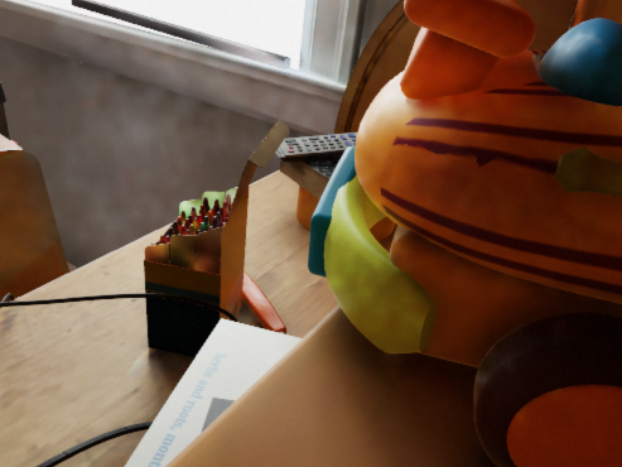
> What's the as-the-crow-flies distance from the spot at (361,396) to the black power cable at pixel (130,428)? I need it in centimetres. Answer in a sentence.
The actual distance between the spot at (361,396) and the black power cable at pixel (130,428) is close to 30.3 centimetres.
> How far away from the viewer does the crayon box at pixel (216,270) sit? I need it in centimetres. Answer in a sentence.
The camera is separated from the crayon box at pixel (216,270) by 38.2 centimetres.
> Compute the depth of the black power cable at pixel (130,428) in camera coordinates. I need it in centimetres. Answer in a sentence.
The distance from the camera to the black power cable at pixel (130,428) is 34.7 centimetres.
> the depth at the spot at (428,80)? I need it in centimetres. Answer in a sentence.
The estimated depth of the spot at (428,80) from the camera is 8.2 centimetres.
> How much greater is the camera distance to the spot at (181,427) than to the spot at (451,61)? I need it in centimetres. Answer in a sentence.
Subtracting the depth of the spot at (451,61) from that of the spot at (181,427) gives 7.6 centimetres.
> Tell me how far into the scene the spot at (476,330) sits, measured from the camera. I need it in centimetres. Answer in a sentence.
The distance from the camera to the spot at (476,330) is 8.5 centimetres.
> Depth estimate for the spot at (258,410), please. I need it in centimetres. Answer in a sentence.
Seen from the camera, the spot at (258,410) lies at a depth of 8.3 centimetres.
> Let me know the depth of the spot at (361,396). I need it in centimetres. Answer in a sentence.
From the viewpoint of this photo, the spot at (361,396) is 8.8 centimetres away.
